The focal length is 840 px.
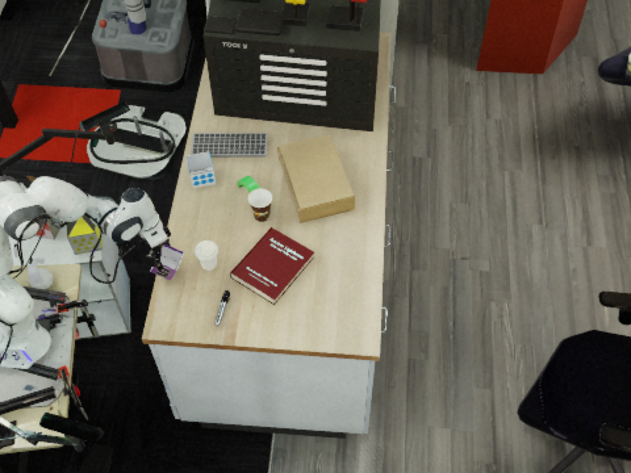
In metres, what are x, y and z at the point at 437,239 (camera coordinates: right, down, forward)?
(0.599, 0.016, 4.164)

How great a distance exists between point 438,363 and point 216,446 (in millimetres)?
1043

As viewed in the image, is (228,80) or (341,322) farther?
(228,80)

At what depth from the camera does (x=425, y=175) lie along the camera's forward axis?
173.14 inches

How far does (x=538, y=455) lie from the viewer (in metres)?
3.532

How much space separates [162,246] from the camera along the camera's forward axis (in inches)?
113.90

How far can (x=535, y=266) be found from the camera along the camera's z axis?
160.21 inches

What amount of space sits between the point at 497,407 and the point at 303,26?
1808 mm

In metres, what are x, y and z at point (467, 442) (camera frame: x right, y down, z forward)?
(0.640, 0.868, 3.568)

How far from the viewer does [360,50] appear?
10.097 feet

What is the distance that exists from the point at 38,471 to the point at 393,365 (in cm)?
158.2

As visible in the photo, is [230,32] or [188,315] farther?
[230,32]

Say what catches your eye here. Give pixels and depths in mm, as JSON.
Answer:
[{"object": "hardcover book", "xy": [259, 267], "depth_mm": 2996}, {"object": "paper cup", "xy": [255, 199], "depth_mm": 3143}, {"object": "brown cardboard box", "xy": [333, 196], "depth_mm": 3113}, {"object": "small keyboard", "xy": [258, 141], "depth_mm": 3359}]

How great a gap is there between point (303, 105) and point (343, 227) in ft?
1.816

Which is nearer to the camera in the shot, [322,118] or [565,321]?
[322,118]

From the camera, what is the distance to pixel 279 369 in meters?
3.050

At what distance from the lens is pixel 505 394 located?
369.0 centimetres

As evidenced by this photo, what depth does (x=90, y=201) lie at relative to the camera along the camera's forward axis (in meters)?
2.660
